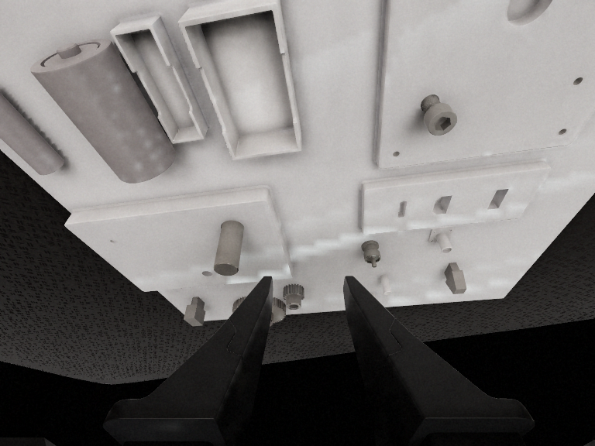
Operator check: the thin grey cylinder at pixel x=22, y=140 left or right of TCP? Left.
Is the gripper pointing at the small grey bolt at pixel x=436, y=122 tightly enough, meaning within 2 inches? Nope.
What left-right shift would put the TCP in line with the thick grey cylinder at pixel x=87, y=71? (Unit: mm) Left: 88 millimetres.
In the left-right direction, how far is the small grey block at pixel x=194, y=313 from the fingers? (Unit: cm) Left: 11.6 centimetres.
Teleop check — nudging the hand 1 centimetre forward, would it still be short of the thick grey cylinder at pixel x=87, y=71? Yep.
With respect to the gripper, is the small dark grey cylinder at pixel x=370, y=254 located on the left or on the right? Right.
